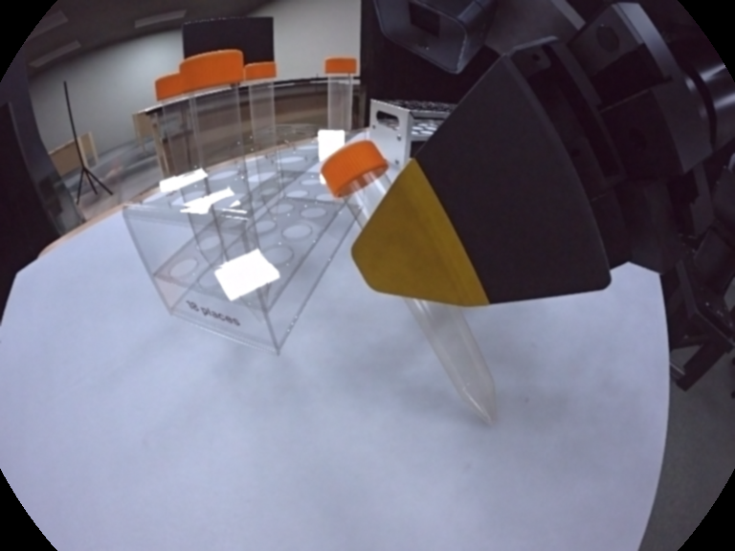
Of the spot at (573, 347) and the clear plastic tube rack seen at (173, 255), the one farther from the camera is the spot at (573, 347).
Seen from the camera, the orange capped tube seen at (465, 357) lies at a depth of 0.091 m.
The spot at (370, 74) is at a depth of 1.201 m.
Relative to the camera, the spot at (103, 252) sits at a depth of 0.187 m.
Of the spot at (417, 473) and the spot at (538, 359), the shallower in depth is the spot at (417, 473).
